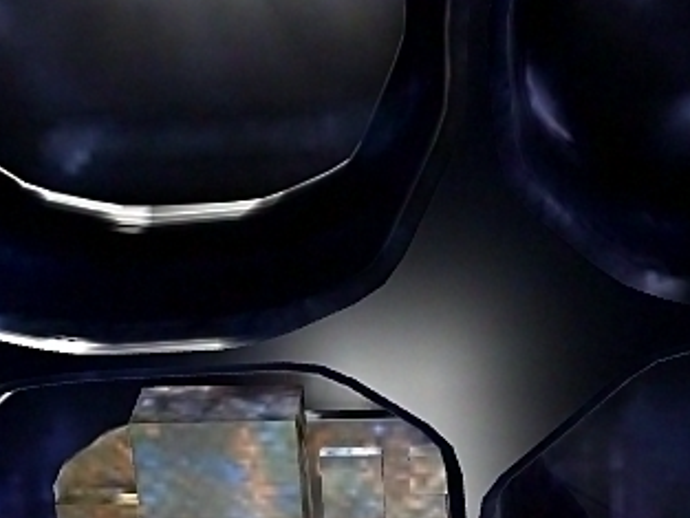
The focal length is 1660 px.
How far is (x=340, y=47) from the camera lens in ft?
0.45

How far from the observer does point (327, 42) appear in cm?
13.6

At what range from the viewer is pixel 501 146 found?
0.397 ft

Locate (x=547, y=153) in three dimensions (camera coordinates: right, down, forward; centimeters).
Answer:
(1.6, -0.8, 13.0)

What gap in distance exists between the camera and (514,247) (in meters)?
0.12

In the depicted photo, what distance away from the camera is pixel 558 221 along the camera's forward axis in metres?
0.12

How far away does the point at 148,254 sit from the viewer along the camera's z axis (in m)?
0.14

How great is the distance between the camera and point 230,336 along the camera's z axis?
0.13 meters

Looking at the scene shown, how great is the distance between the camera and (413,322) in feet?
0.42

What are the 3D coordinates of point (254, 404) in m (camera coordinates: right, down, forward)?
(-0.008, 0.013, 0.145)

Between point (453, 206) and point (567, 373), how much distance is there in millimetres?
17

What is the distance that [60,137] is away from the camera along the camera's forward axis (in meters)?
0.14

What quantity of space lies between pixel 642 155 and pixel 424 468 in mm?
34

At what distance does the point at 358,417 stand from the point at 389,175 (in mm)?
25

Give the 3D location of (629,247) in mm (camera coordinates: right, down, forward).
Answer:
(22, -1, 128)
